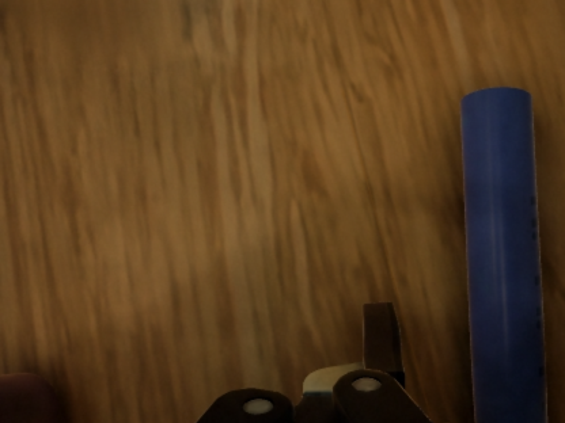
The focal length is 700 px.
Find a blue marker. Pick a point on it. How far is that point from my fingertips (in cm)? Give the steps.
Where the fingertips would meet: pixel (489, 336), depth ≈ 16.9 cm
Blue marker: pixel (486, 212), depth ≈ 17.1 cm
Ahead = object depth - fingertip depth = 17.1 - 16.9 = 0.2 cm
Right of the fingertips ≈ 0.0 cm
Down from the fingertips ≈ -3.0 cm
Straight-line distance = √(ahead² + right² + down²) = √(0.2² + 0.0² + (-3.0)²) = 3.0 cm
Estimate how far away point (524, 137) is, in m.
0.17
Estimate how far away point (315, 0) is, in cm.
20.0
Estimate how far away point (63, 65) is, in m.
0.20
